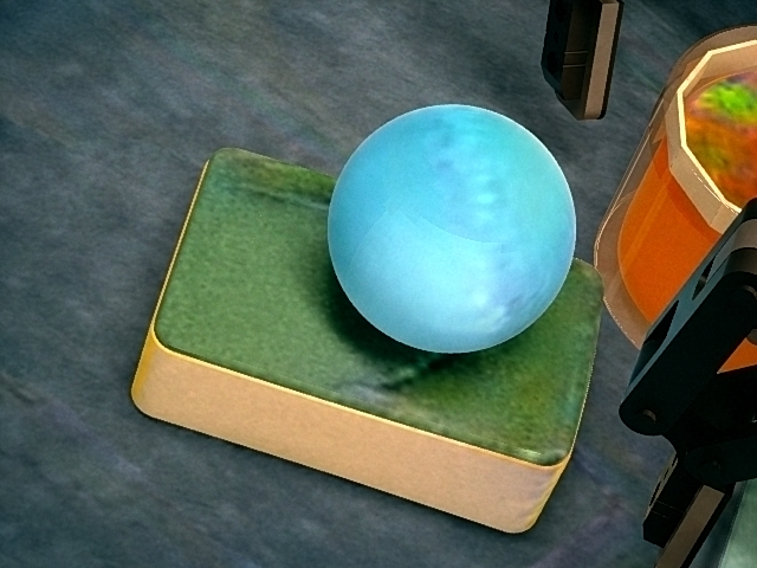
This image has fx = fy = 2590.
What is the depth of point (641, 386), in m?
0.562
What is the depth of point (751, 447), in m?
0.564
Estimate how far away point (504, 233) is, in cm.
61.3
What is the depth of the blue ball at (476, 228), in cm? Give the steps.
Real size: about 6.0 cm
Endpoints: (327, 228), (576, 228)
Size in pixels = 576 - 327 = 249 px
Depth = focal length * real size / size in pixels = 2590 * 6.0 / 249 = 62.4 cm
